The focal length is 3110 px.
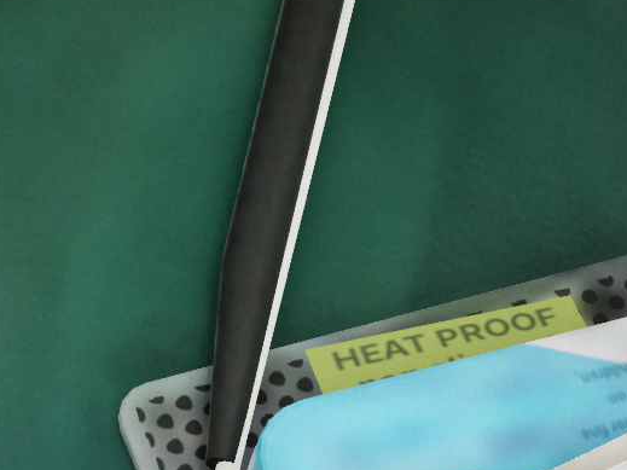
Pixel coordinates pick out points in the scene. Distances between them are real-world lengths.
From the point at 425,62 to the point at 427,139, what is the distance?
1.7cm

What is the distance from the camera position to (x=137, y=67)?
582 mm

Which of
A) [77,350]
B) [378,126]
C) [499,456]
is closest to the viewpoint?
[499,456]

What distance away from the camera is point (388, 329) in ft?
1.833

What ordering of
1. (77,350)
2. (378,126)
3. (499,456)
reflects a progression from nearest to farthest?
(499,456) < (77,350) < (378,126)

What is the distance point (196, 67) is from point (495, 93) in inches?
2.26

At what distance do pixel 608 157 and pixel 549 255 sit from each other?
1.01 inches

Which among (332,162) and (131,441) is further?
(332,162)

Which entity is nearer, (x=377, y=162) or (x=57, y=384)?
(x=57, y=384)

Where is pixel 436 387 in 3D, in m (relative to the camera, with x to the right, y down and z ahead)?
(0.020, 0.025, 0.517)

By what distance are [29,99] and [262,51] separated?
46mm

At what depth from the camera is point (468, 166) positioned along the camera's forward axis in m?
0.583

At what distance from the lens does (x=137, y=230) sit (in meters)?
0.563

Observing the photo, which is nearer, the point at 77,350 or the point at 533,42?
the point at 77,350

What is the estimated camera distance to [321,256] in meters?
0.567

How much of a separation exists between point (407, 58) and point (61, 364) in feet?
0.314

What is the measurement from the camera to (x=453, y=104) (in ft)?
1.933

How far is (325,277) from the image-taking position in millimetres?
565

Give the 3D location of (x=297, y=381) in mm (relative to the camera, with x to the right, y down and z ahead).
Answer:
(-3, 26, 550)

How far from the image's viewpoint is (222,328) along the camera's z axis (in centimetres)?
54.5

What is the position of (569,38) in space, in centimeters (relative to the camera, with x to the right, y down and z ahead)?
(4.9, -3.8, 60.2)

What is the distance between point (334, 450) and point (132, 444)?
0.151 ft

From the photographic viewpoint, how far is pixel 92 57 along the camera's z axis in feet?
1.906
